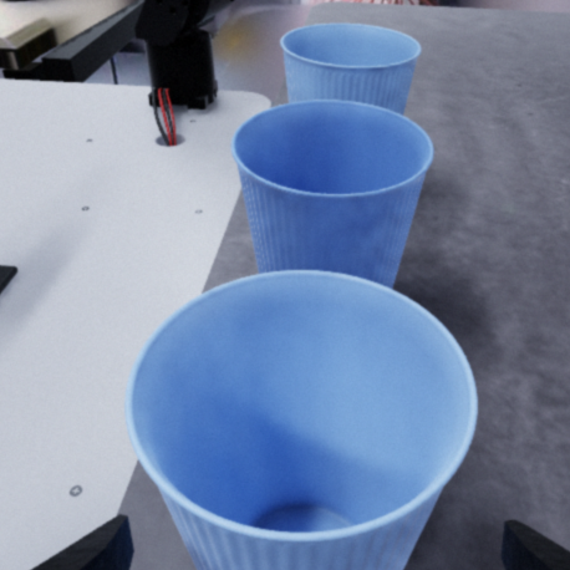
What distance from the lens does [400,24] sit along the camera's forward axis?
0.779m

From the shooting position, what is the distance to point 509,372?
0.294m

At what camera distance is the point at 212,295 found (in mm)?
174

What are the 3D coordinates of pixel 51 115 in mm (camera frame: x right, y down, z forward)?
(-214, -157, 556)

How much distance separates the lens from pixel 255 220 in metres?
0.252

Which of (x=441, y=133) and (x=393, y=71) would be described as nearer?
(x=393, y=71)

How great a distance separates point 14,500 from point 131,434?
0.495ft

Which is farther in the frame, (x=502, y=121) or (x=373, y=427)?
(x=502, y=121)

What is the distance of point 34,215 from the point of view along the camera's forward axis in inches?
16.60

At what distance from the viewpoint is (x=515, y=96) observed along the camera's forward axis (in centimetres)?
58.1

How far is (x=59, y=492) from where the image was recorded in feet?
0.836

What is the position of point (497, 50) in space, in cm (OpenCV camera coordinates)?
(25.7, -28.4, 69.5)

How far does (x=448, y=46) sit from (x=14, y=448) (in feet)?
2.130

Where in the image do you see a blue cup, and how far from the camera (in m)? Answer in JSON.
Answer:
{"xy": [355, 204], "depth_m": 0.222}

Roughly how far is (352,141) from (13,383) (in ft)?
0.674

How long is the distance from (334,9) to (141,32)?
0.415 metres

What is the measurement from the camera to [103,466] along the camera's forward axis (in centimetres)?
26.4

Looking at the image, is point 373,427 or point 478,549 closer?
point 373,427
